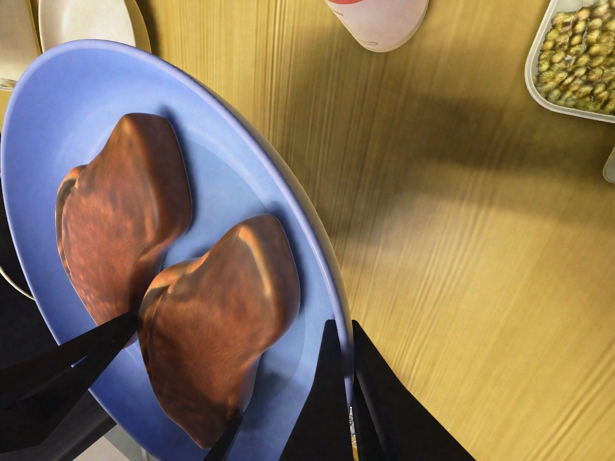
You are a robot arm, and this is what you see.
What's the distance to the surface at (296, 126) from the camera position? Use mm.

285 mm

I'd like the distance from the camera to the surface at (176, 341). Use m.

0.120 m

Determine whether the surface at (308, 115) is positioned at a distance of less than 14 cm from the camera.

nope

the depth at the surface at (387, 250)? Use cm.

27.9 cm

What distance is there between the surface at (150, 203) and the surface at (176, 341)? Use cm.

6.4 cm

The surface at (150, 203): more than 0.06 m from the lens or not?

yep

